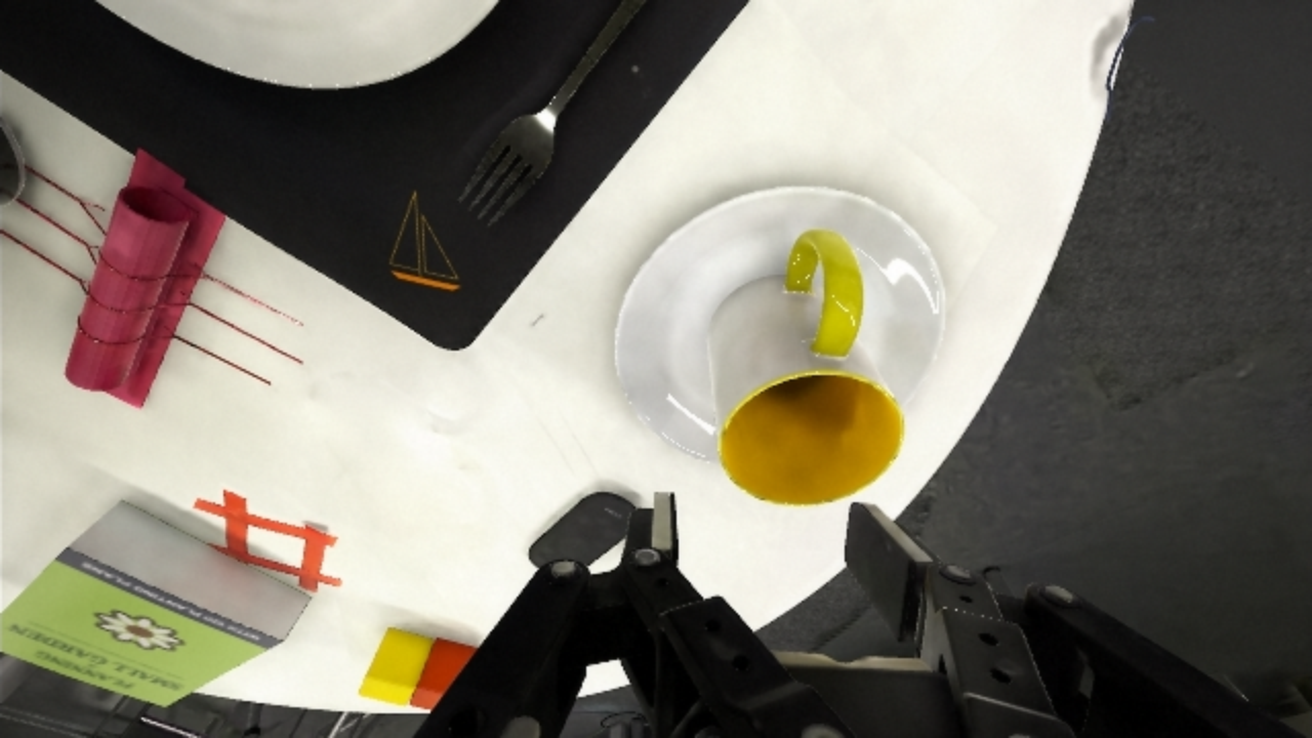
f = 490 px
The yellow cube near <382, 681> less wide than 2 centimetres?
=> no
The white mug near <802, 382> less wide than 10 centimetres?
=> yes
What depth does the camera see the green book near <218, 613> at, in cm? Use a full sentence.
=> The green book near <218, 613> has a depth from the camera of 43 centimetres.
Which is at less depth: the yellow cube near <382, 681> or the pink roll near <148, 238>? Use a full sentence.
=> Of the yellow cube near <382, 681> and the pink roll near <148, 238>, the camera is closer to the pink roll.
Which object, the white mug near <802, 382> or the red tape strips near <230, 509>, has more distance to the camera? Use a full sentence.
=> Given the white mug near <802, 382> and the red tape strips near <230, 509>, the farther one from the lens is the red tape strips.
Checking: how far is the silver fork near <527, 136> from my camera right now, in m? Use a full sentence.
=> The silver fork near <527, 136> sits 0.24 metres from the camera.
